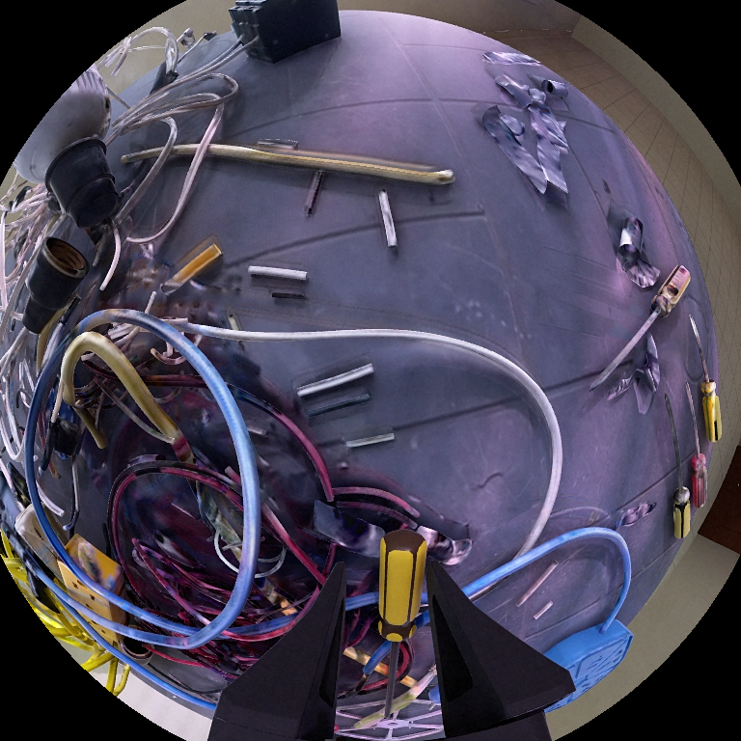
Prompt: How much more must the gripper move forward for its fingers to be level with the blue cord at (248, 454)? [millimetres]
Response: ~8 mm.

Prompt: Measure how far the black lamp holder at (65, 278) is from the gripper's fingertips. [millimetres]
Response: ~226 mm.

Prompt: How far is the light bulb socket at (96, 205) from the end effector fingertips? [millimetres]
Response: ~239 mm.

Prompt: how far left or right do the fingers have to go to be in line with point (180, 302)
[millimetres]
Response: Left: 112 mm.

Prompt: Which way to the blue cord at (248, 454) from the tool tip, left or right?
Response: Left.

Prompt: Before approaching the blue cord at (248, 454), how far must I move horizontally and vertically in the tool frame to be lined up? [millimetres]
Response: Left: 51 mm; up: 53 mm.

